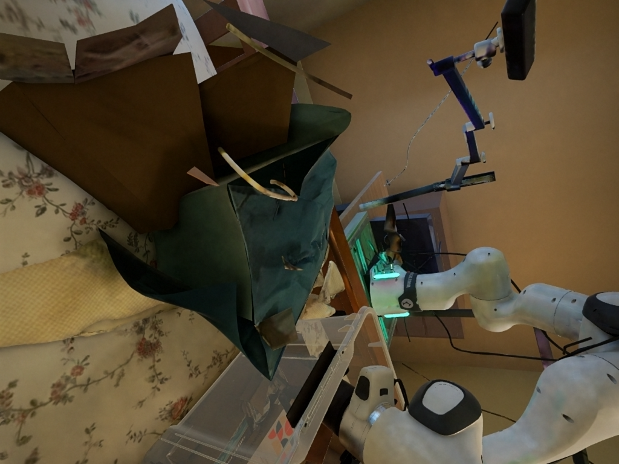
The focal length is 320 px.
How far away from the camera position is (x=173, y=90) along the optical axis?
1.173 ft

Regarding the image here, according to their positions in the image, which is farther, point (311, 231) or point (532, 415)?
point (532, 415)

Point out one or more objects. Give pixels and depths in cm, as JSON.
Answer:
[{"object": "teal bag", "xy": [272, 255], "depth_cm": 39.5}]

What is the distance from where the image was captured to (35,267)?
362 mm

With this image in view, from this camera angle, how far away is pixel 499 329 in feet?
2.923

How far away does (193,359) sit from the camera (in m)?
0.543

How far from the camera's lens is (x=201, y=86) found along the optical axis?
37.4 centimetres

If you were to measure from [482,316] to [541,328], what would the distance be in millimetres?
152

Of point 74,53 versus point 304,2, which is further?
point 304,2

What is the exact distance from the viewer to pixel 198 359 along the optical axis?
0.550 m

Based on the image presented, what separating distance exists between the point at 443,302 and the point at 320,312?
37.6 cm

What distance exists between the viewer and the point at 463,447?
1.305 ft

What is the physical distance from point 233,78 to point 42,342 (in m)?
0.376

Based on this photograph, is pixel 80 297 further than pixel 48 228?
Yes

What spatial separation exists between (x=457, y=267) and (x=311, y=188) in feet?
2.136

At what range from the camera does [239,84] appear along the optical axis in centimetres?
36.1

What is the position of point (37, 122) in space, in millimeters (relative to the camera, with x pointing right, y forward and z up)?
(-271, 316, 108)

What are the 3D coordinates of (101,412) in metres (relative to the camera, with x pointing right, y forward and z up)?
(-0.274, 0.418, -0.237)
